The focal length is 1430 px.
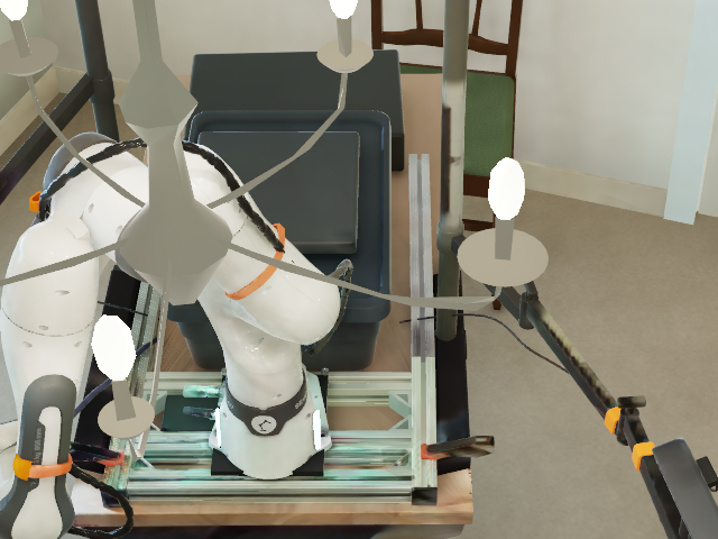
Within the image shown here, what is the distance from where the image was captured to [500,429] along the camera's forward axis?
3.326 meters

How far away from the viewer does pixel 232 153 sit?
96.21 inches

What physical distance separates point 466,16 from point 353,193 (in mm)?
498

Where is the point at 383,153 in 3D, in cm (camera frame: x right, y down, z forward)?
(4.2, -20.1, 248.5)

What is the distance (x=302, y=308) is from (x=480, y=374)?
5.366ft

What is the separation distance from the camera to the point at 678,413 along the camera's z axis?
3349 millimetres

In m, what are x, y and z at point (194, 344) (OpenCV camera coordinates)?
(-0.265, 0.120, 2.306)

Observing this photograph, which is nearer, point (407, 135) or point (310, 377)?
point (310, 377)

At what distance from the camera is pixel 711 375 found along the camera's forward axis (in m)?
3.440

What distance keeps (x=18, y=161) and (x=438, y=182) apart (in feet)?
3.028

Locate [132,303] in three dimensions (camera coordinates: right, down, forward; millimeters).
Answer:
(-387, 59, 2454)

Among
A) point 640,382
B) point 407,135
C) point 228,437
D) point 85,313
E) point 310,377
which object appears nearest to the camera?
point 85,313

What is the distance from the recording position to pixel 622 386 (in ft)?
11.218

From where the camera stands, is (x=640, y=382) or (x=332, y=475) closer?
(x=332, y=475)

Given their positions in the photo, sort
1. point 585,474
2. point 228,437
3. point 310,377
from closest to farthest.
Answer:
point 228,437 < point 310,377 < point 585,474

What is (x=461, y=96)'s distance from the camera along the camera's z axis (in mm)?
2027

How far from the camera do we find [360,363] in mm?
2338

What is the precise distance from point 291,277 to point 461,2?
433 mm

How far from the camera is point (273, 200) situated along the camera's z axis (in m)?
2.346

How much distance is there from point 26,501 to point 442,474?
0.705m

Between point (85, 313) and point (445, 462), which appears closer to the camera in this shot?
point (85, 313)

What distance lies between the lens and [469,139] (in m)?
3.428

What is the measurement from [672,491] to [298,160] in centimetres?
100.4
